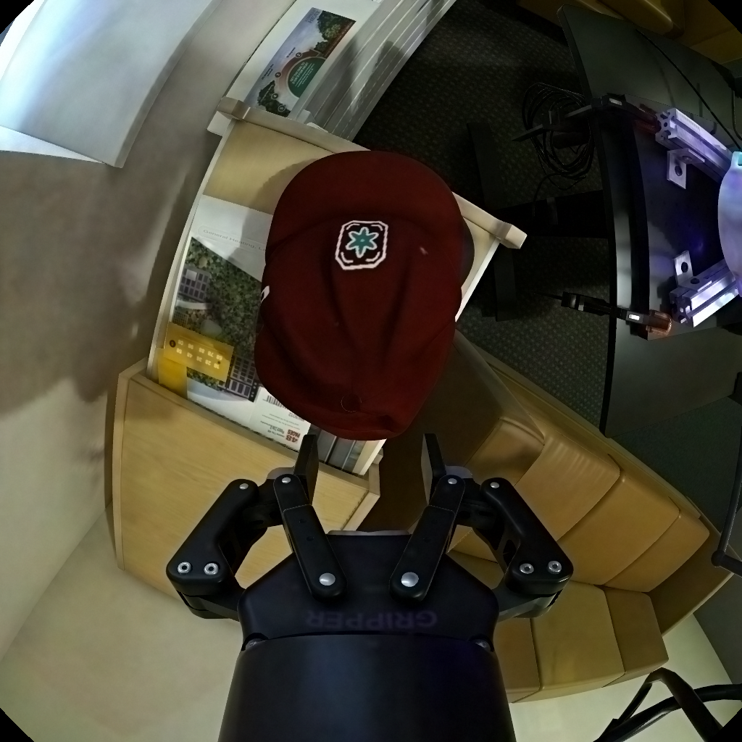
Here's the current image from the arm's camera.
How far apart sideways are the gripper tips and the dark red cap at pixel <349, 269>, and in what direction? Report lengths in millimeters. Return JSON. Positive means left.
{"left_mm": 15}
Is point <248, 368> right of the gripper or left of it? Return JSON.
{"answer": "left"}
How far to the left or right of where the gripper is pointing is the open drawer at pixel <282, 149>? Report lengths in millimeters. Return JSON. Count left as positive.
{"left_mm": 99}
